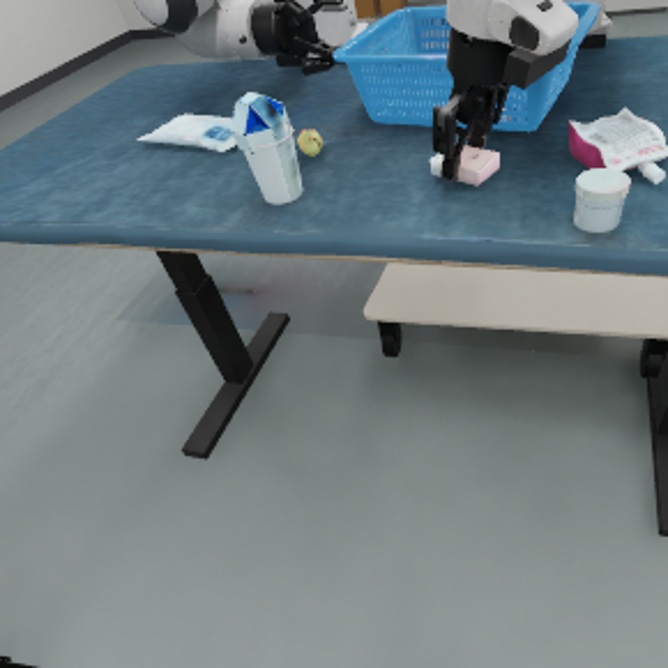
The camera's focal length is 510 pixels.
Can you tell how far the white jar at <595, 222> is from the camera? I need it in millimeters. 515 millimetres
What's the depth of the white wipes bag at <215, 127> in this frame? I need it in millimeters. 914 millimetres
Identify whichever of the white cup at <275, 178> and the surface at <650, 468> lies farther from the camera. the surface at <650, 468>
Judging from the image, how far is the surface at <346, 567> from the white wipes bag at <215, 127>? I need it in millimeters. 883 millimetres
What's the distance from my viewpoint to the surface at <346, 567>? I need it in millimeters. 1063 millimetres
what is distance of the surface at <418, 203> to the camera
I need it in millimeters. 645 millimetres
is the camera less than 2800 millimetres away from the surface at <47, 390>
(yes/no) yes
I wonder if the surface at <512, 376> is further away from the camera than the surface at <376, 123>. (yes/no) yes
